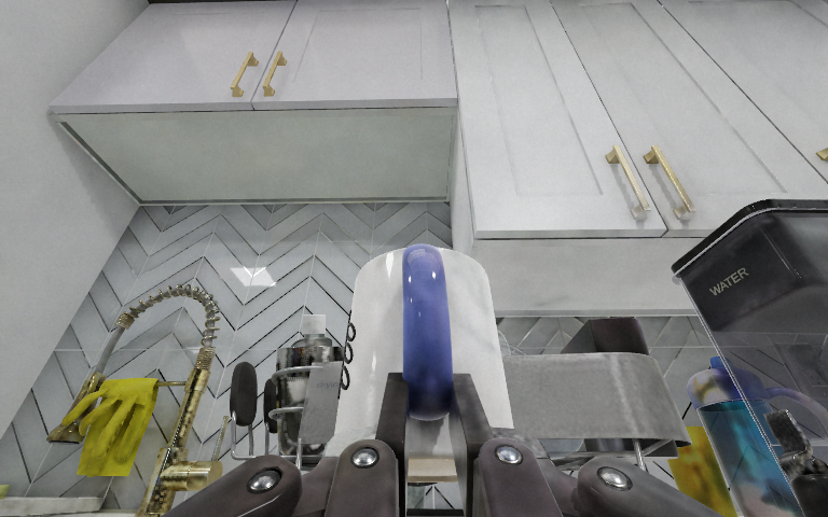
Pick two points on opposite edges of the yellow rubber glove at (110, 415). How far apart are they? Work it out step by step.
Physical span: about 16.3 cm
Edge pixels: (110, 379), (110, 475)
Apparent span = 475 - 379 = 96 px
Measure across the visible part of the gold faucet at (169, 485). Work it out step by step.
Physical span: about 5.5 cm
Edge pixels: (150, 478), (182, 491)
Apparent span = sqrt((182 - 150)^2 + (491 - 478)^2) = 35 px
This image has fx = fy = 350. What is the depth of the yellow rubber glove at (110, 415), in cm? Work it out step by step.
Distance = focal length * physical span / apparent span = 350 * 16.3 / 96 = 59.4 cm
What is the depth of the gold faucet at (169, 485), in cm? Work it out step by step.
Distance = focal length * physical span / apparent span = 350 * 5.5 / 35 = 55.0 cm
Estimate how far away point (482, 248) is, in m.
0.599
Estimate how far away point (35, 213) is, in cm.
75.0
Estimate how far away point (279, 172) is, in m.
0.937
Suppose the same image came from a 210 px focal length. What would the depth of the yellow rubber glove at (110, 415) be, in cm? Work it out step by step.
Distance = focal length * physical span / apparent span = 210 * 16.3 / 96 = 35.7 cm
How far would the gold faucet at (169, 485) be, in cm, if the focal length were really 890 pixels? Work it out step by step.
Distance = focal length * physical span / apparent span = 890 * 5.5 / 35 = 139.9 cm
